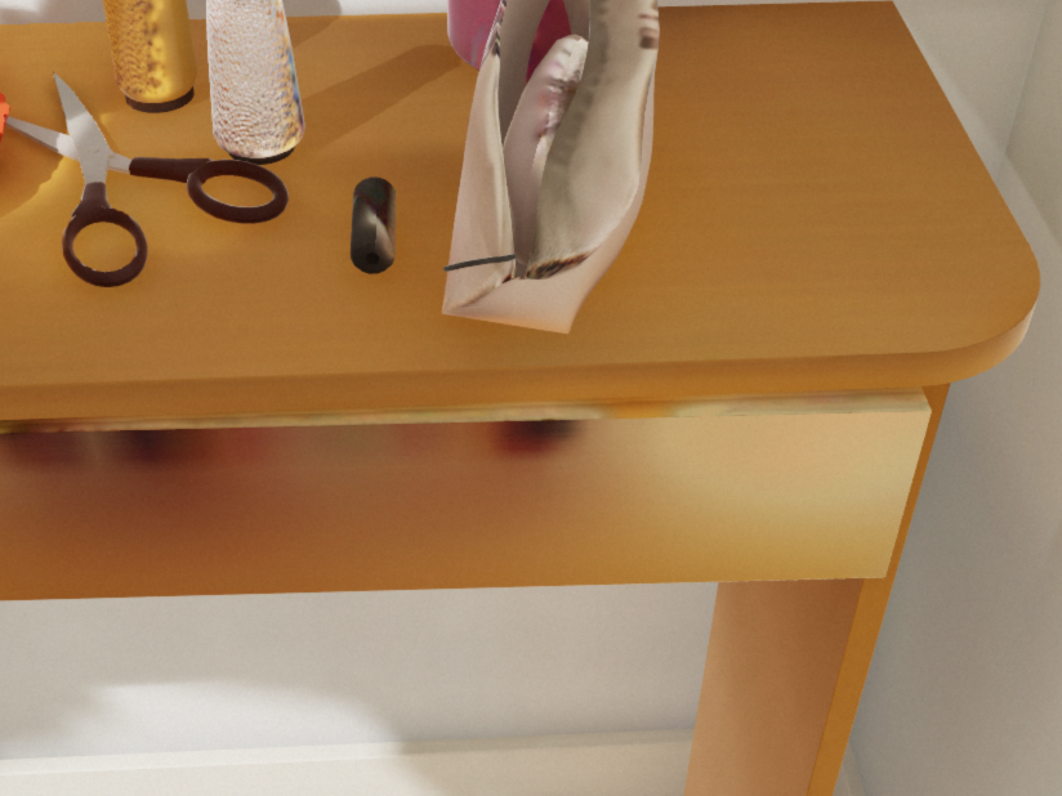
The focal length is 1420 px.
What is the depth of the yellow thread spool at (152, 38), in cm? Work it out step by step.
Physical size ≈ 4.0 cm
Endpoints: (109, 45), (192, 32)
Apparent size = √((192 − 109)² + (45 − 32)²) = 84 px
Distance from the camera = focal length × physical size / apparent size = 1420 × 4.0 / 84 = 67.6 cm
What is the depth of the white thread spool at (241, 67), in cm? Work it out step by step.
Physical size ≈ 3.8 cm
Endpoints: (209, 70), (294, 64)
Apparent size = √((294 − 209)² + (70 − 64)²) = 85 px
Distance from the camera = focal length × physical size / apparent size = 1420 × 3.8 / 85 = 63.5 cm
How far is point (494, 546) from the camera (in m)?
0.613
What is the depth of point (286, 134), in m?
0.651
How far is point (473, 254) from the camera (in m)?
0.550
